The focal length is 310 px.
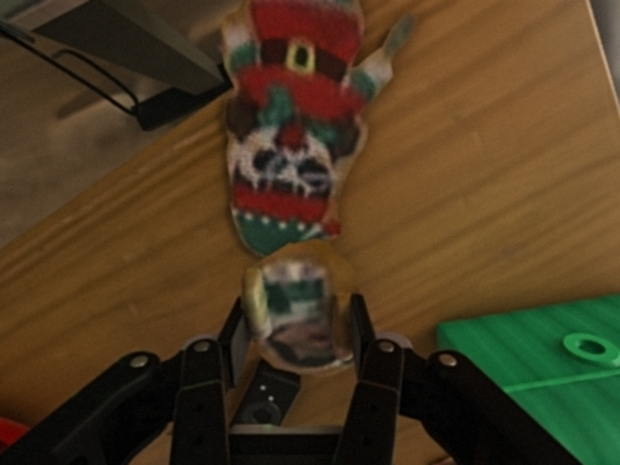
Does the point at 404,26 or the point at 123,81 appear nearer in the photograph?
the point at 404,26

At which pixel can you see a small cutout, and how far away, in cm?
(307,306), 14.8 cm

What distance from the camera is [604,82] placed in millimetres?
162

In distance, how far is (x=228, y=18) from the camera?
15.2cm

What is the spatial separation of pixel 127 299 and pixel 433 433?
0.614ft

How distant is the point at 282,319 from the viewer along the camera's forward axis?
0.15 metres

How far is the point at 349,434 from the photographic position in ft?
0.23

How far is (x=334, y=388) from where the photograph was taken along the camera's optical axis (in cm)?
22.0

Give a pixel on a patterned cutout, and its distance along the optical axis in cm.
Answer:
(313, 147), 16.9 cm

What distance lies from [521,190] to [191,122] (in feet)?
0.63

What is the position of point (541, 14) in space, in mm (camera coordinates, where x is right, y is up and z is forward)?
(117, 110, 153)

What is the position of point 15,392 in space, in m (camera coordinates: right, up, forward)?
(-0.206, -0.112, 0.220)

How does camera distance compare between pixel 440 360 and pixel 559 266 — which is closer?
pixel 440 360

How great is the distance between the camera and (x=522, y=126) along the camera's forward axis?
16.8 cm

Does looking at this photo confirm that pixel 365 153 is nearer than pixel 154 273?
Yes

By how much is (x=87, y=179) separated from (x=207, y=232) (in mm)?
1203

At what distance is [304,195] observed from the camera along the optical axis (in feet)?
0.58

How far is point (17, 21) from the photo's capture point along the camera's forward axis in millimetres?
358

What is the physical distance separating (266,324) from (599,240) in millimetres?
209
